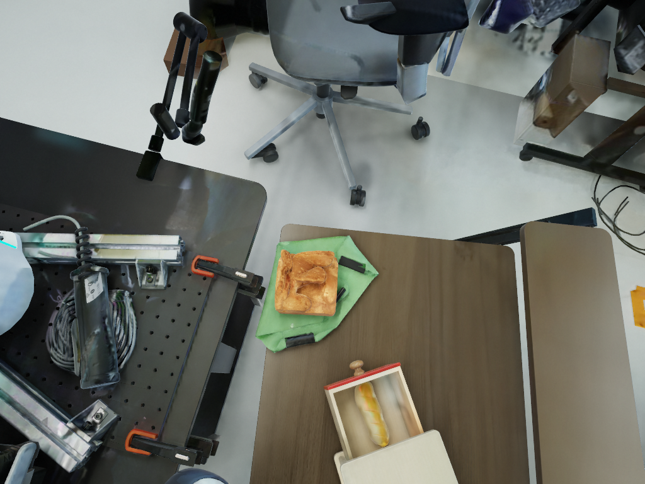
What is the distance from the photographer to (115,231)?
699 millimetres

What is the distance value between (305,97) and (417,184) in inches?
23.21

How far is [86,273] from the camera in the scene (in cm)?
60.9

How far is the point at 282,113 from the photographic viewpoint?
1.704 metres

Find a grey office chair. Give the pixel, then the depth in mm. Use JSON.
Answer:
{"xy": [353, 42], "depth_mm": 1161}

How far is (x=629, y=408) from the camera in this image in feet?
1.957

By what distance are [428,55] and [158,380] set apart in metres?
0.913

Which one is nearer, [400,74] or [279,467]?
[279,467]

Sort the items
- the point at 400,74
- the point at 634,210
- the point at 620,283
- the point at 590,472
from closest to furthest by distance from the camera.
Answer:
1. the point at 590,472
2. the point at 400,74
3. the point at 620,283
4. the point at 634,210

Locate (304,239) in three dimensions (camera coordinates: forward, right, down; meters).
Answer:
(0.780, -0.034, -0.004)

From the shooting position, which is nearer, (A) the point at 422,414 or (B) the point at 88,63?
(A) the point at 422,414

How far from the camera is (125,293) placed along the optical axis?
65.0 cm

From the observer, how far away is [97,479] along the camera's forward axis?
586 mm

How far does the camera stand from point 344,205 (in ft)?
5.202

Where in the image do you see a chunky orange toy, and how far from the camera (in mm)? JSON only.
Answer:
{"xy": [308, 295], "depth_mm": 702}

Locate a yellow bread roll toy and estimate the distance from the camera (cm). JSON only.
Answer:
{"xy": [368, 414], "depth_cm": 65.5}

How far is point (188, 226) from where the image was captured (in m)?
0.710

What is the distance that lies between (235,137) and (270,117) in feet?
0.550

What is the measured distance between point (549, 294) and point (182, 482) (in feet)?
1.842

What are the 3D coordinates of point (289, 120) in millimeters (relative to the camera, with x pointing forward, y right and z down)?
(1534, -122, -446)
